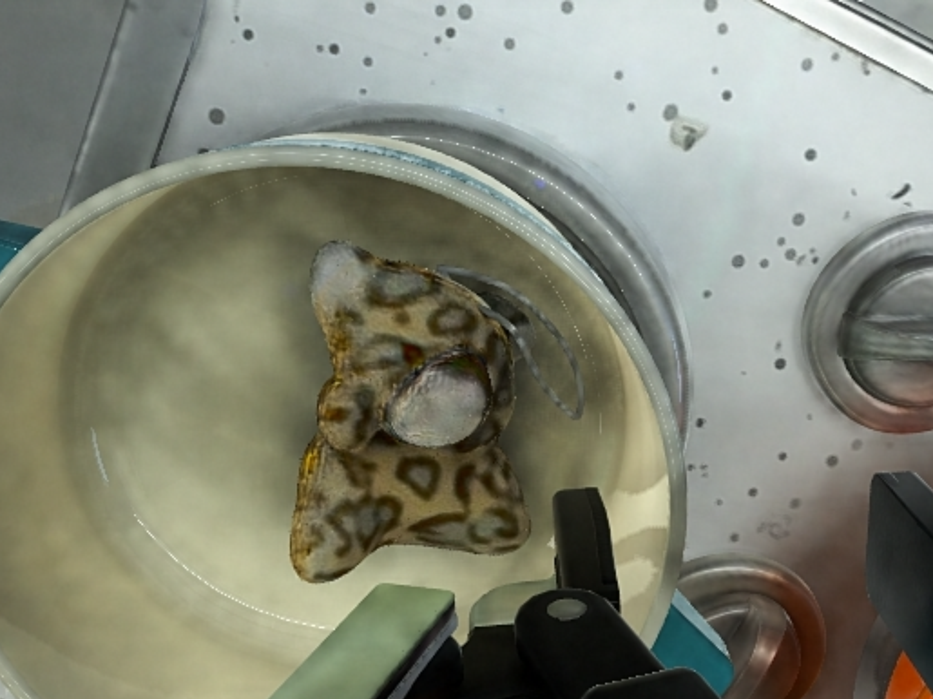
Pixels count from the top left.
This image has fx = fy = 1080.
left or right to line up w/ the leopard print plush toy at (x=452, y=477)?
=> left
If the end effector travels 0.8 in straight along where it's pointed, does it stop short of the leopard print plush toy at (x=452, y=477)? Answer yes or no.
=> yes
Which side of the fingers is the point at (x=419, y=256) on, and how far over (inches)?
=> left by 2.1 in
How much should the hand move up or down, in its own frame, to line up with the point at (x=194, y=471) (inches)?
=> down by 0.5 in
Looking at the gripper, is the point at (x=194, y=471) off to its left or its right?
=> left
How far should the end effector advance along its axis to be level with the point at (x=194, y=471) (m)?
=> 0.064 m
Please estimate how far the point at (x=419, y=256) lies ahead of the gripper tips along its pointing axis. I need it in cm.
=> 6.4 cm
